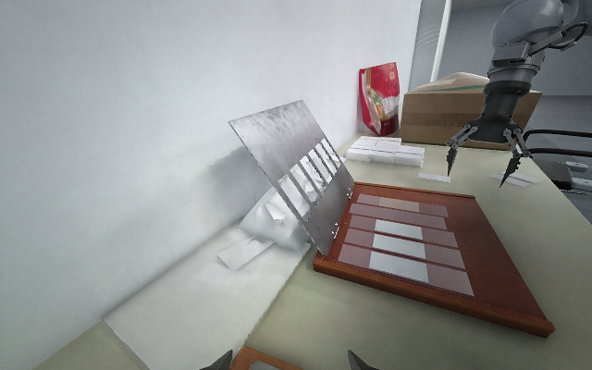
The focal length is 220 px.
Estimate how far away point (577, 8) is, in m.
0.36
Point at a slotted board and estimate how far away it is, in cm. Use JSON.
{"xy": [295, 125], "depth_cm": 44.3}
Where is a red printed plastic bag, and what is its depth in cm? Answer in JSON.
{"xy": [379, 117], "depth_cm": 100.4}
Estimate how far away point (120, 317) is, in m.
0.28
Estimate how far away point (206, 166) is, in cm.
37.7
